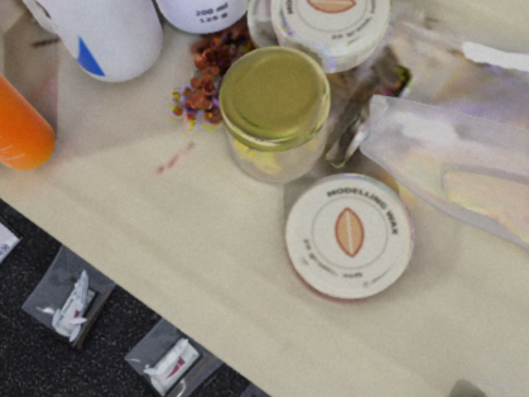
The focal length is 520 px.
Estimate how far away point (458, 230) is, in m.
0.224
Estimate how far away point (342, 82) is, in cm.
25.2
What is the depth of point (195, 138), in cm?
25.1
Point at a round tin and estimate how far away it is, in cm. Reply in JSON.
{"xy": [369, 240], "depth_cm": 20.7}
